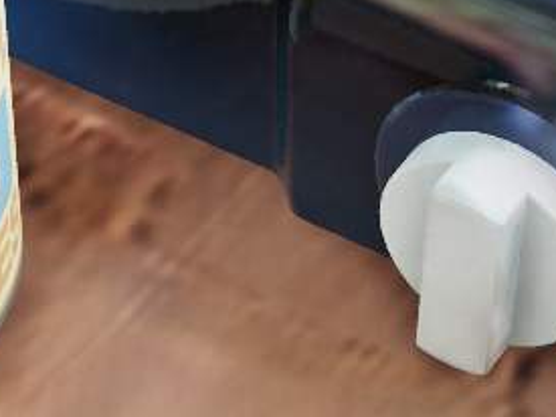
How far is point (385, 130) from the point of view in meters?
0.47

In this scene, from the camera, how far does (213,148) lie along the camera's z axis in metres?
0.50

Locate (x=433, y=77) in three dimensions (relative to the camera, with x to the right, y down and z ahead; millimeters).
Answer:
(18, -15, 457)

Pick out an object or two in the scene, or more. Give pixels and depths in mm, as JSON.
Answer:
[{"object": "stove knob", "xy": [516, 217], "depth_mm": 449}]

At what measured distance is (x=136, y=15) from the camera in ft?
1.60

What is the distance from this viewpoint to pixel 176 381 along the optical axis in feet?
1.54

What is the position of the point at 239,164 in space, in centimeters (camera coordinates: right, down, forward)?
(-0.5, -0.5, 49.6)

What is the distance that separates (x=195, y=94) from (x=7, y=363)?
0.147 ft

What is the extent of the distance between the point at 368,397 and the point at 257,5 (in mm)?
50

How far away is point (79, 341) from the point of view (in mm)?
474

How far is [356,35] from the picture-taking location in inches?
18.14

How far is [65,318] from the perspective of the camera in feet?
1.56

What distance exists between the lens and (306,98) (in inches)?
18.59
